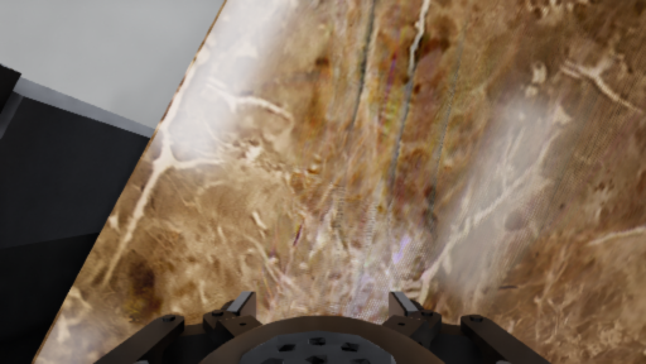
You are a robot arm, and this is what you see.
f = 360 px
Give me the range from the camera to pixel (x=482, y=38). Use centimeters. Number only.
Answer: 27.7
Give me the depth of pixel (x=604, y=148). Use centimeters. Number only.
Answer: 27.4
From this vantage point, how far off is pixel (x=303, y=202), in centimeters? Number only.
Answer: 27.3
Depth of pixel (x=165, y=176) from the viewer, in centimeters? Number only.
Answer: 27.4
For pixel (x=11, y=285) and pixel (x=464, y=238), how much farther from the camera is the first, in centimeters? Number only.
Answer: 31.2
Is pixel (x=288, y=44) more distant from the camera than 60 cm? (yes/no)
Answer: no
